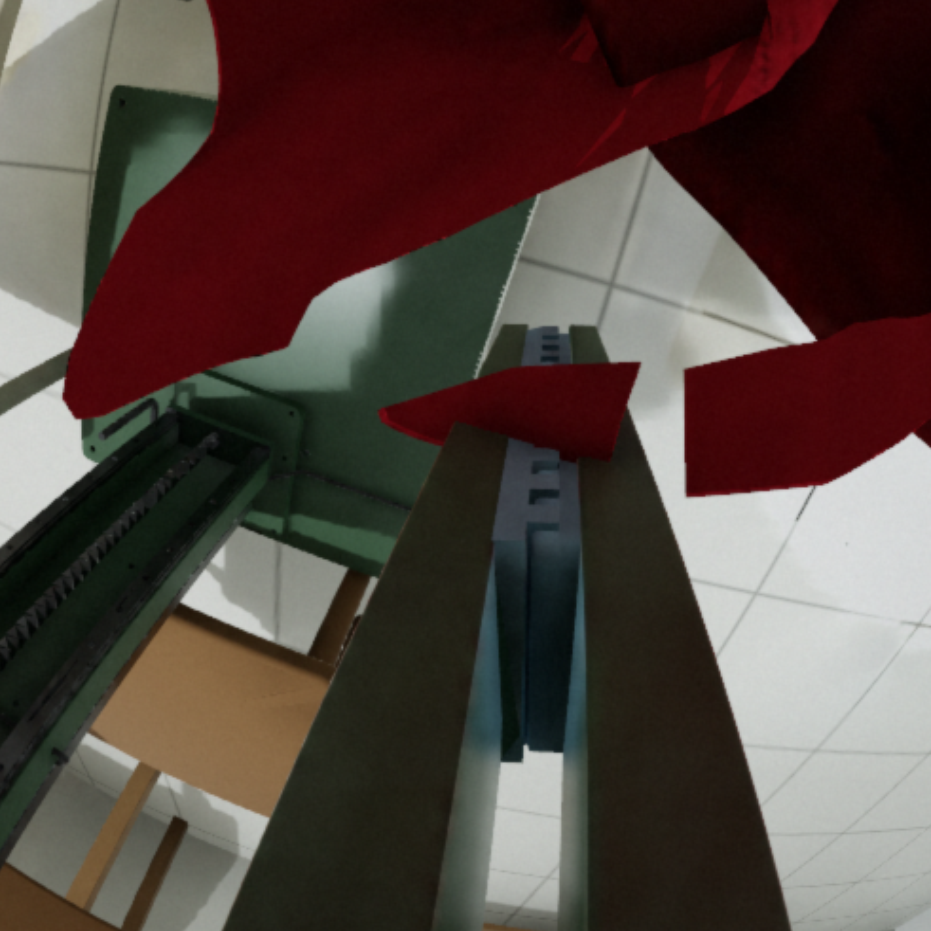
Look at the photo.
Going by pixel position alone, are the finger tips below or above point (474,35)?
Below.
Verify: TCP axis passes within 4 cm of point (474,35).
nope
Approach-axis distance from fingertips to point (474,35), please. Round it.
Roughly 2 cm.
